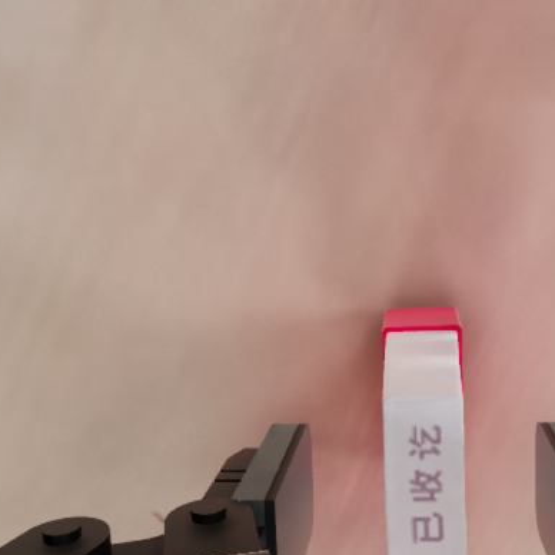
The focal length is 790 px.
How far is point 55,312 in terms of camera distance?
0.681 ft

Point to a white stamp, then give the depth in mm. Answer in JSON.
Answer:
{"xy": [418, 517], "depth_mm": 132}

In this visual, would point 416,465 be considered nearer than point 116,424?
Yes

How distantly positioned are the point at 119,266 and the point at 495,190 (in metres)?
0.10

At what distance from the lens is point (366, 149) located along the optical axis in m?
0.19

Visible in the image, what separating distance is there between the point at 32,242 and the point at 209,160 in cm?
5.0

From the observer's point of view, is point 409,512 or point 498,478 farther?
point 498,478

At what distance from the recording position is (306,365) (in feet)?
0.65

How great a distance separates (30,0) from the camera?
0.640 feet

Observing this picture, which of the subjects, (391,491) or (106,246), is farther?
(106,246)

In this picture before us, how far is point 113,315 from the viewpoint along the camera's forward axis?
205 mm

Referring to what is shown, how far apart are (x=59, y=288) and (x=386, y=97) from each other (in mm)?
95

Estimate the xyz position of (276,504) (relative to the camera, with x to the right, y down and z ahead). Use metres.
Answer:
(0.000, 0.033, 0.118)

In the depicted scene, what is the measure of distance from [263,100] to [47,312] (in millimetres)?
77

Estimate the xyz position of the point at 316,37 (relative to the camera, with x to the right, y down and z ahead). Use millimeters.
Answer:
(9, -56, 185)

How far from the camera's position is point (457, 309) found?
0.624ft

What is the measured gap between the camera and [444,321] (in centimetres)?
17.5

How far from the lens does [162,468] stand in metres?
0.21
